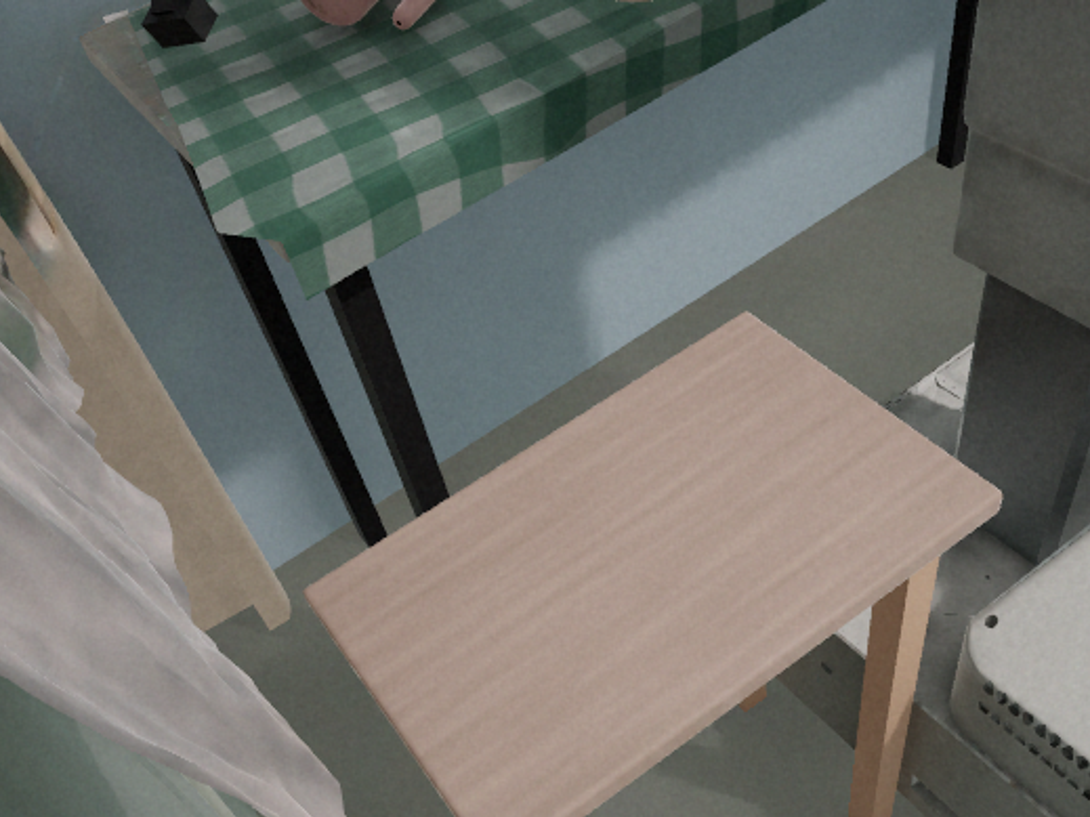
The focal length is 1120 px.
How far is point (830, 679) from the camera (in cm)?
111.1
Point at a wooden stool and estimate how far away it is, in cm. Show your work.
Position in the image: (656, 610)
Endpoints: (450, 810), (958, 462)
Size in pixels = sqrt((958 - 450)^2 + (810 - 462)^2) = 616 px
Physical size ≈ 41.6 cm
Depth = focal length * physical size / size in pixels = 1120 * 41.6 / 616 = 75.6 cm
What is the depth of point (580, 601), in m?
0.757
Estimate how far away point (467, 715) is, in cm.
71.8
